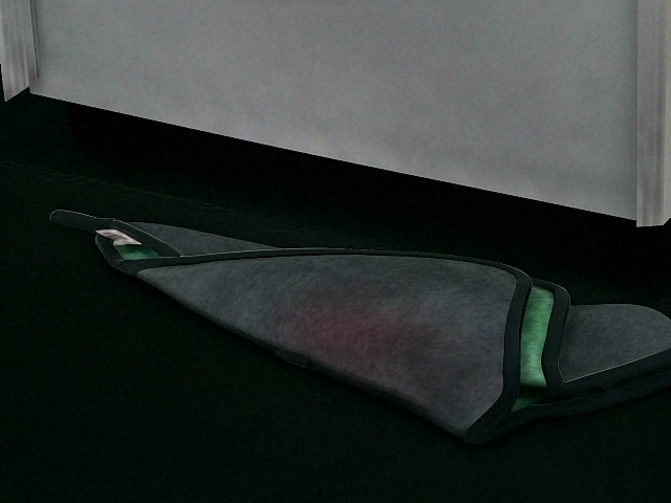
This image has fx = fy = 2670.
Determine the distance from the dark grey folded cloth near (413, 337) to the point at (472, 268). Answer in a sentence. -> The distance is about 0.07 meters.
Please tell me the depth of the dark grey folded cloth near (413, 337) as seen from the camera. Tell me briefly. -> Roughly 1.21 meters.
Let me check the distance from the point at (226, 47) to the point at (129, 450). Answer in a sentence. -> The distance is about 0.25 meters.
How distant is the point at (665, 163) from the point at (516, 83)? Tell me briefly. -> roughly 0.08 meters
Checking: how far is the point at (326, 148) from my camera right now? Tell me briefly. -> About 1.34 meters.
